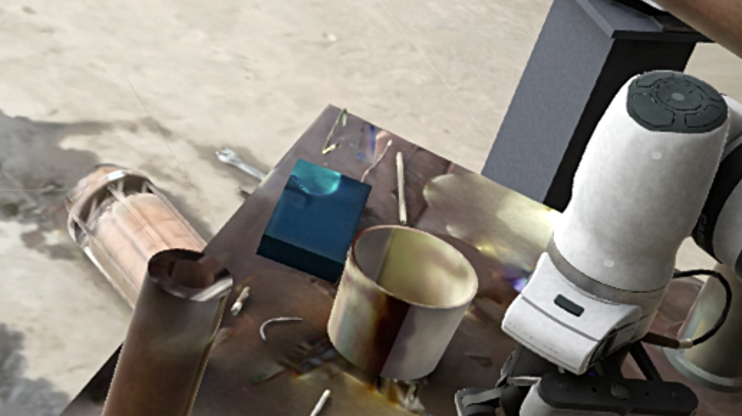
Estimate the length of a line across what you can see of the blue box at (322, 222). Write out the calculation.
Physical span ≈ 7.3 cm
Edge pixels: (275, 205), (354, 235)
Apparent span = √((354 - 275)² + (235 - 205)²) = 85 px
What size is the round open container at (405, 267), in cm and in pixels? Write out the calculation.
Physical span ≈ 12.9 cm
Edge pixels: (363, 369), (430, 235)
Apparent span = √((430 - 363)² + (369 - 235)²) = 150 px
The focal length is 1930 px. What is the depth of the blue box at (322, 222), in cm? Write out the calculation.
Depth = focal length · physical span / apparent span = 1930 · 7.3 / 85 = 165.8 cm
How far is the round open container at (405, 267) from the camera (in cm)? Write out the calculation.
Depth = focal length · physical span / apparent span = 1930 · 12.9 / 150 = 166.0 cm
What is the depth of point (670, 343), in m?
1.387
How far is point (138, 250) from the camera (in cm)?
261.7
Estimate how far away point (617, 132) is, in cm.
126.1
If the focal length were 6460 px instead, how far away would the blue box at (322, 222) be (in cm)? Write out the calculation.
Depth = focal length · physical span / apparent span = 6460 · 7.3 / 85 = 554.8 cm
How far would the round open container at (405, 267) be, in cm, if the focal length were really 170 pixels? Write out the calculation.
Depth = focal length · physical span / apparent span = 170 · 12.9 / 150 = 14.6 cm
